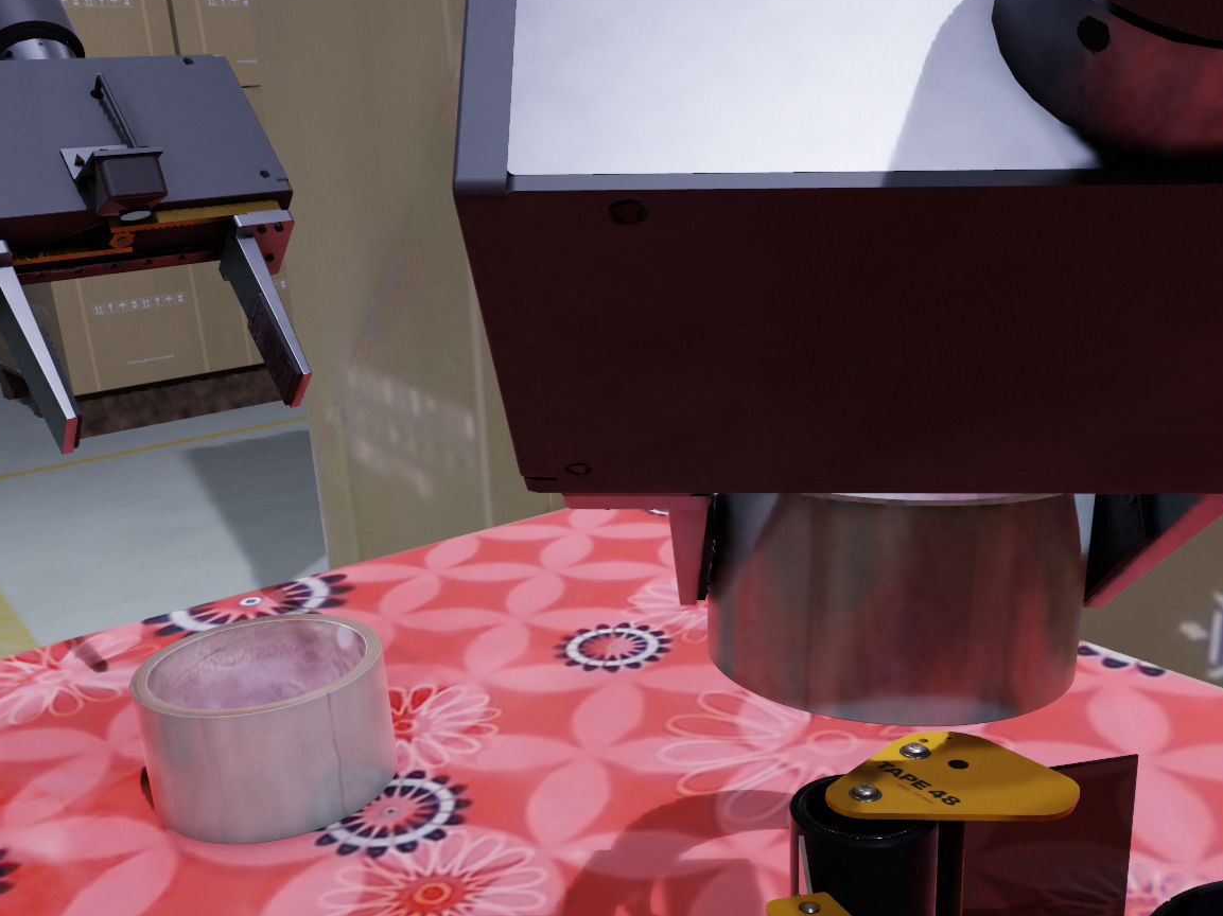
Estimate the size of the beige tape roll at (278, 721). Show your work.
Real span ≈ 8.4 cm
Edges: (143, 753), (390, 704)
Span in pixels = sqrt((390 - 143)^2 + (753 - 704)^2) = 252 px
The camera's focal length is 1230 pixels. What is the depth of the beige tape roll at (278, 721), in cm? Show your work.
Depth = focal length * real span / span in pixels = 1230 * 8.4 / 252 = 41.0 cm
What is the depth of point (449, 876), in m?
0.385
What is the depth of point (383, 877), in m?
0.387
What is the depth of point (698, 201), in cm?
13.3
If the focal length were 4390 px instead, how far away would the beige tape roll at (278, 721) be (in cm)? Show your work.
Depth = focal length * real span / span in pixels = 4390 * 8.4 / 252 = 146.3 cm
